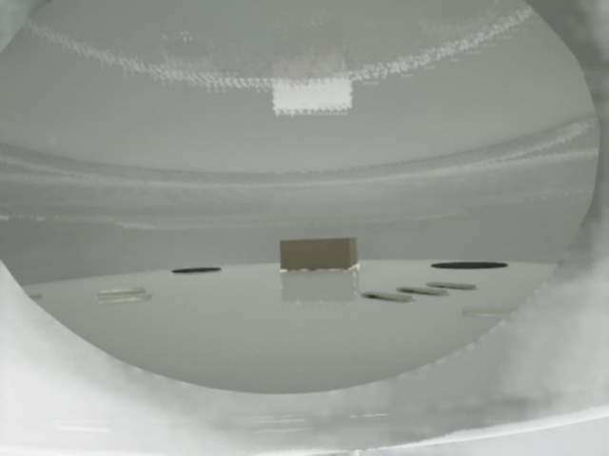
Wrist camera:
> Depth to the spot at (x=62, y=253), please.
0.100 metres
> Nearer to camera: the spot at (x=241, y=217), or the spot at (x=464, y=169)?
The spot at (x=464, y=169)
> How far back from the lens is the spot at (x=507, y=221)?
0.105 metres
> Give me the direct distance from the spot at (x=241, y=217) to the spot at (x=436, y=243).
0.058 metres
> Which is at less depth: the spot at (x=355, y=210) or the spot at (x=11, y=143)?
The spot at (x=11, y=143)
> how far is it the spot at (x=507, y=221) to the spot at (x=355, y=210)
0.043 metres
> Find the depth of the spot at (x=436, y=243).
0.118 metres
